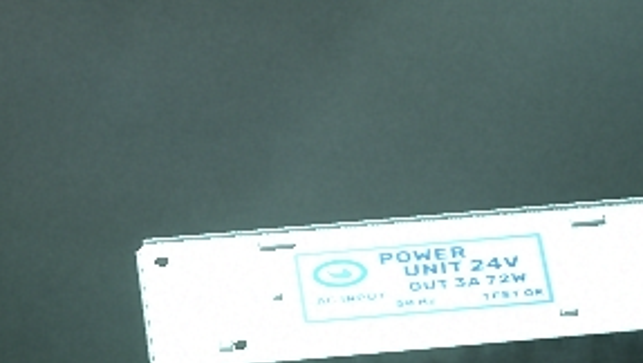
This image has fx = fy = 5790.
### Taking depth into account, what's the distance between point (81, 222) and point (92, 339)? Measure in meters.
approximately 0.04 m

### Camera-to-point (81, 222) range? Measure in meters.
approximately 1.31 m

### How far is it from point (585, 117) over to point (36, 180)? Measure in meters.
approximately 0.13 m

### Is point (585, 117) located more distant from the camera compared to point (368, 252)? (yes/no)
yes

